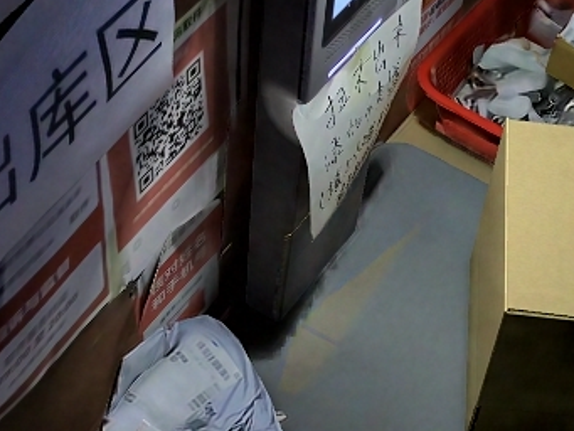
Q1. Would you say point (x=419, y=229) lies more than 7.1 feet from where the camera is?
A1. No

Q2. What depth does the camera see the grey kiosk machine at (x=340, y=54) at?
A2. 4.4 feet

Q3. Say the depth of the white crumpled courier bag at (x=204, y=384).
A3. 4.9 feet

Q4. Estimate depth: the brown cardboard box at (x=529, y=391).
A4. 4.8 feet

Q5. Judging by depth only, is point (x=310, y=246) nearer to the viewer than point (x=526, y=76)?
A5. Yes

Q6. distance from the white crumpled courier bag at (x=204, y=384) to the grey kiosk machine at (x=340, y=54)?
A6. 1.3 feet

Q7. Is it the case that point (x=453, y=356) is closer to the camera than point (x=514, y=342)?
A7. No

